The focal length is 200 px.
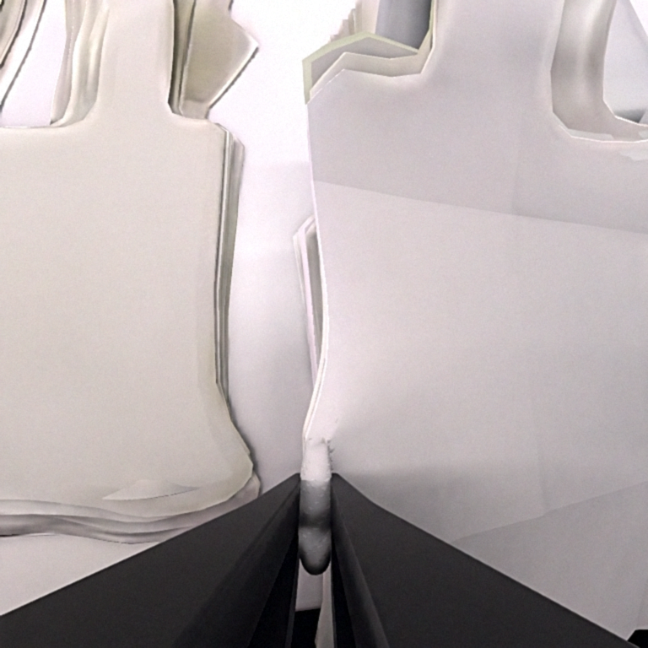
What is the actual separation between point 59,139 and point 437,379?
0.408 metres

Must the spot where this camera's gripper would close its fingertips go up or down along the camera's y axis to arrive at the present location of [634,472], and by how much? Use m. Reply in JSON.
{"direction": "down", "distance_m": 0.036}

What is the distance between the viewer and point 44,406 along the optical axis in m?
0.178

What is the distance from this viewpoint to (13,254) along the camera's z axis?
0.194 m

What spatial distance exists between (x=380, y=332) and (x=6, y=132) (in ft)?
1.387

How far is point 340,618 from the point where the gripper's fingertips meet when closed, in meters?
0.027

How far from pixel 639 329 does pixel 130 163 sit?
0.455 metres

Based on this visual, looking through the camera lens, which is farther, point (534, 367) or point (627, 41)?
point (627, 41)

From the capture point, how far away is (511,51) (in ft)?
0.353

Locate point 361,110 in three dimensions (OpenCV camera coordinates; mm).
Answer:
(18, -101, 95)

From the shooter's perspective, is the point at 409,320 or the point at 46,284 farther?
the point at 46,284

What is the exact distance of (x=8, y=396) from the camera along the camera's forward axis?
17.9cm

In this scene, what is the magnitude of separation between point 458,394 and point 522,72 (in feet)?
0.590

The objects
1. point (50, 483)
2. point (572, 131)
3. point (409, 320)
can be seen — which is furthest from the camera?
point (50, 483)

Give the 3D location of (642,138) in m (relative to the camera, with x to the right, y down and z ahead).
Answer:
(0.217, -0.126, 0.138)

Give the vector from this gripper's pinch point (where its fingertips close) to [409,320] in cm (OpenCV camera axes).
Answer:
(4.5, -5.9, 3.2)

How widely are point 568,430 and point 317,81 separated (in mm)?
224

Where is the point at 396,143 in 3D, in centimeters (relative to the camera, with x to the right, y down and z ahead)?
(3.7, -9.1, 10.2)

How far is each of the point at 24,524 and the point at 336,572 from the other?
314 mm

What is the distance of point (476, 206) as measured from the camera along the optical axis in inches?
4.58

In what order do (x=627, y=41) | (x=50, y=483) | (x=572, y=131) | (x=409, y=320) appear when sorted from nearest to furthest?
(x=409, y=320)
(x=572, y=131)
(x=50, y=483)
(x=627, y=41)

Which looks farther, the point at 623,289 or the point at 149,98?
the point at 149,98

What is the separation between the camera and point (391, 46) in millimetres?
96

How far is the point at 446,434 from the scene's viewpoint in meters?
0.096

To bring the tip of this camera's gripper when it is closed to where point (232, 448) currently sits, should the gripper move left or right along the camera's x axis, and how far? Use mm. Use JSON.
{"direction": "left", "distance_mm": 79}

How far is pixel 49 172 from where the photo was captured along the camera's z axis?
20.4 centimetres

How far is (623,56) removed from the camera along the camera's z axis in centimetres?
20.9
